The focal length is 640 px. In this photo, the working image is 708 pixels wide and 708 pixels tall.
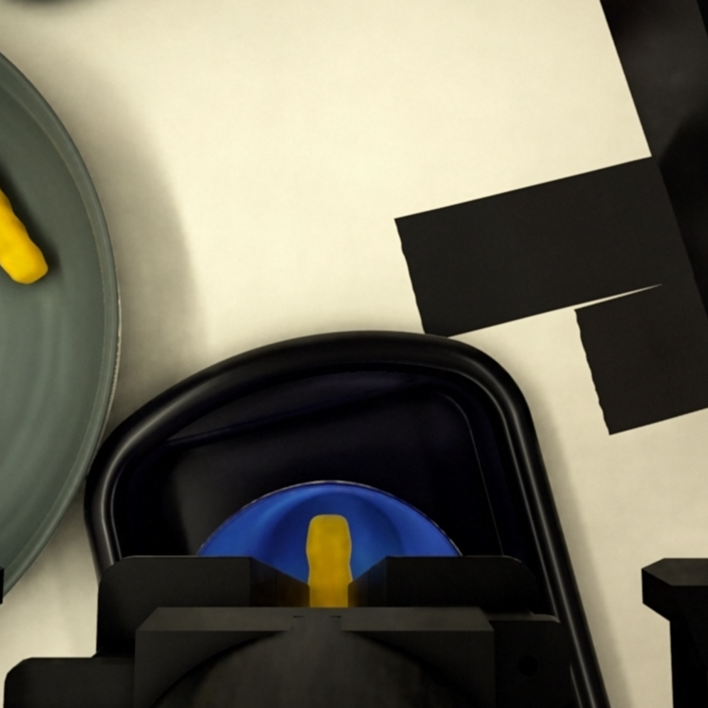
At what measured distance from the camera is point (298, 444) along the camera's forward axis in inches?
9.44

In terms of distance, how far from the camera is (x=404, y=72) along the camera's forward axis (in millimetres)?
256

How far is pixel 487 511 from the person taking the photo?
23.8cm

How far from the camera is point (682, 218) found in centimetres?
101.2

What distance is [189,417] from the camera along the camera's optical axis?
0.701ft

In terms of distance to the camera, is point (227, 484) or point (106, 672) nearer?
point (106, 672)

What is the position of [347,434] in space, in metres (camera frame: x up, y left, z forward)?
(-0.030, 0.002, 0.240)

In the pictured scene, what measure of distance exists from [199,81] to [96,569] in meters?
0.187

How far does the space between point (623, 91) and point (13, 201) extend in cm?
24.3

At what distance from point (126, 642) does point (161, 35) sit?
23.1cm

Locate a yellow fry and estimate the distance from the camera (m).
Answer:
(5, 222), 0.229 m

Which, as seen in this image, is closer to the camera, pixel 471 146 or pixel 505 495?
pixel 505 495

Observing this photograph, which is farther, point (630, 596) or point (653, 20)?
point (653, 20)

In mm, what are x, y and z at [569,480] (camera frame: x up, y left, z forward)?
(-48, -82, 242)

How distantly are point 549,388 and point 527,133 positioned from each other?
0.333 ft

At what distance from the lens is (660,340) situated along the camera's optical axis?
0.811 feet

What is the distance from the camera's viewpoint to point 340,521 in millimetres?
180

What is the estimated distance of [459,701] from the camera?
80mm
